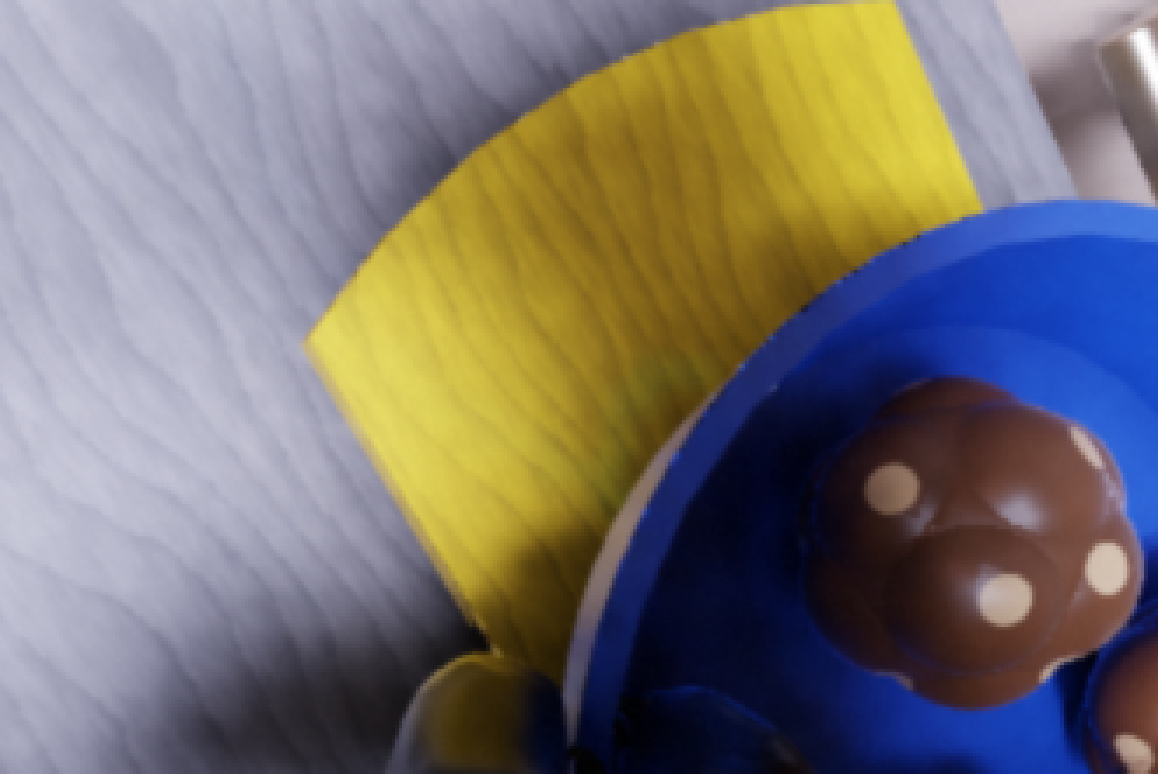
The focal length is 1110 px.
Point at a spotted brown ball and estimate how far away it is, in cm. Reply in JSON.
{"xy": [918, 541], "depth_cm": 9.4}
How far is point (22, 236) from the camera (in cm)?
12.7
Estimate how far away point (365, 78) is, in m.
0.136
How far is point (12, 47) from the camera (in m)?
0.125
